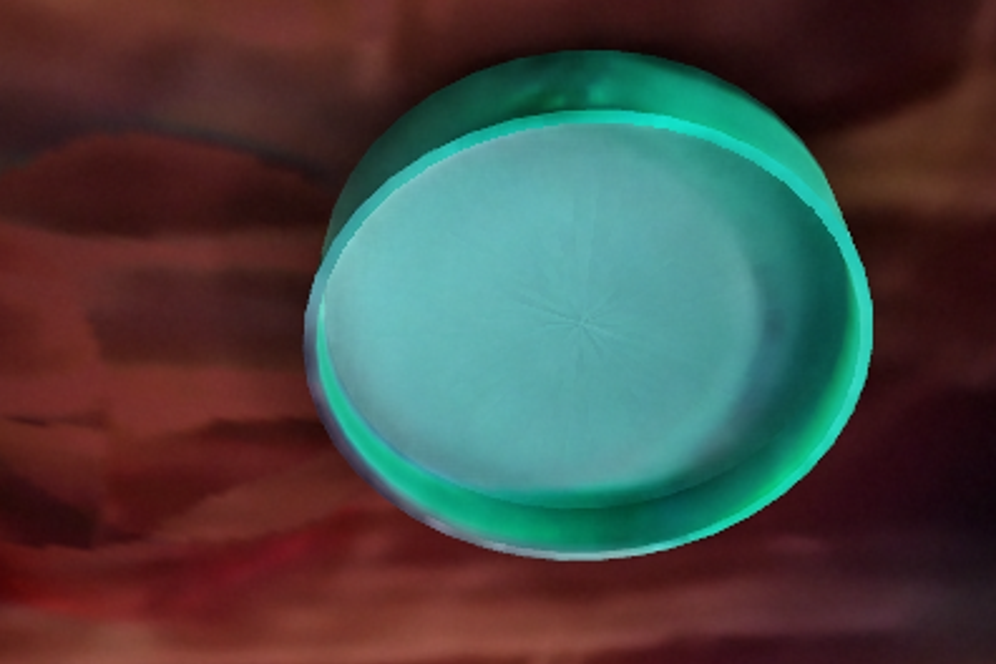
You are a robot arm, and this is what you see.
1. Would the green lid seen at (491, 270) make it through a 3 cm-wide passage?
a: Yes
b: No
b: No
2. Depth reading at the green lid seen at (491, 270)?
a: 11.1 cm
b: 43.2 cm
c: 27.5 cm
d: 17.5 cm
d: 17.5 cm
